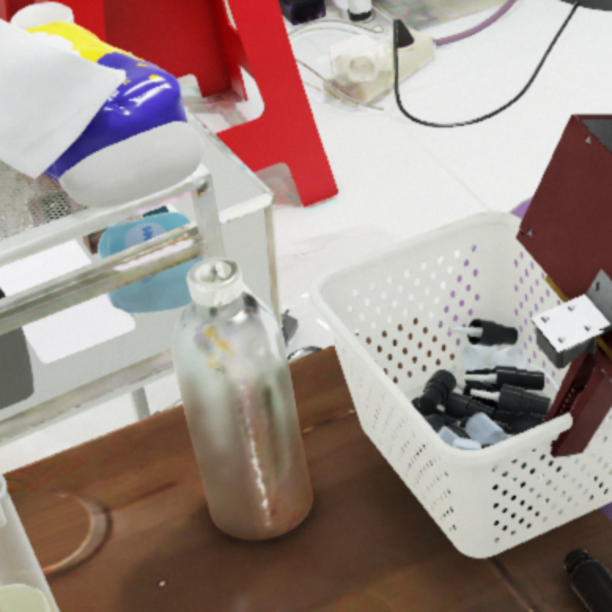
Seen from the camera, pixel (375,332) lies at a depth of 99.9 centimeters.
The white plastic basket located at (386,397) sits 90.5 centimeters from the camera.
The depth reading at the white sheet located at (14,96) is 99.1 centimeters.
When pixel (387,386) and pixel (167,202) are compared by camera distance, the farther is pixel (167,202).
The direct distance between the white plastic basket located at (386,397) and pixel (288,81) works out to 106.9 centimeters.
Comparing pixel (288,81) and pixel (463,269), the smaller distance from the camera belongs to pixel (463,269).
